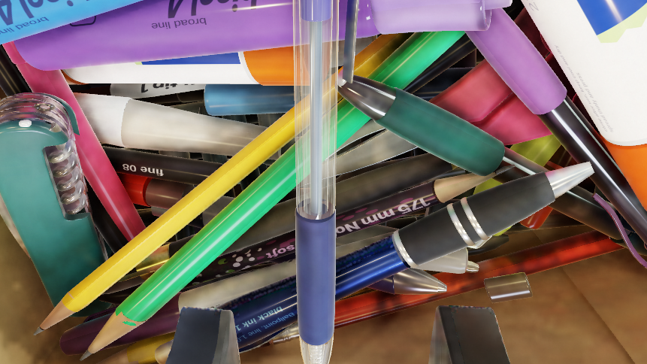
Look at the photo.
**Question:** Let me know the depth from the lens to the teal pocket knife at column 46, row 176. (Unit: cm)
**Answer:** 15.8 cm or so.

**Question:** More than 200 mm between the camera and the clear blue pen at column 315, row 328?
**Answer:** No

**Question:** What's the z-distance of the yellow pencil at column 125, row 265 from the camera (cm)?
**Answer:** Somewhere near 16.6 cm.

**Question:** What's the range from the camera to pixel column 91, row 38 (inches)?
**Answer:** I'd say 5.5 in.

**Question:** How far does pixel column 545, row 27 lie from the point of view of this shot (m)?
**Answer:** The camera is 0.128 m from pixel column 545, row 27.

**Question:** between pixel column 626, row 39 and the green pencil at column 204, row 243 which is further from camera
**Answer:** The green pencil at column 204, row 243 is deeper.

